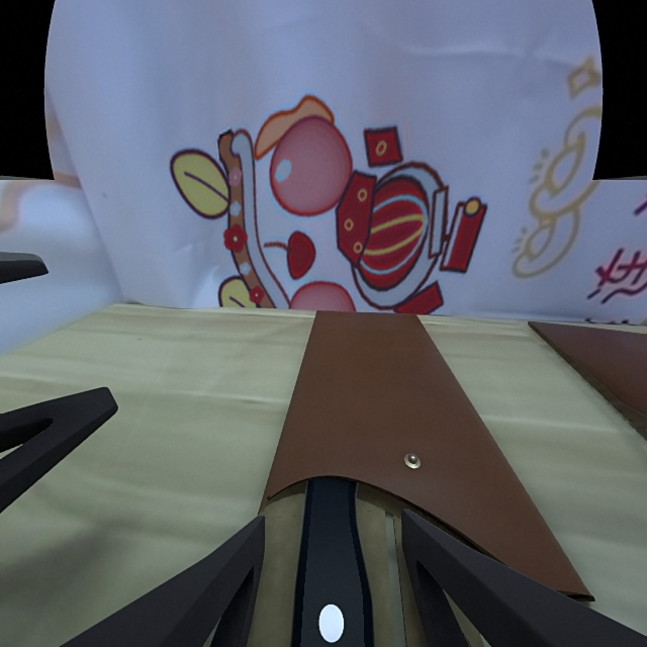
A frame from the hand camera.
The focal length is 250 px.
Q1. Check which is nearer my gripper tips — the brown leather blade guard near 622,370 or the spot at 362,486.
A1. The spot at 362,486.

Q2. what sideways move puts the gripper in line with the spot at 441,366 in millimeters?
A2. Right 89 millimetres.

Q3. What is the Euclidean distance from the gripper fingertips to the spot at 303,363 in millimeters?
A3. 117 millimetres.

Q4. Camera frame question: should the TCP go up or down to point at the spot at 441,366?
A4. Up.

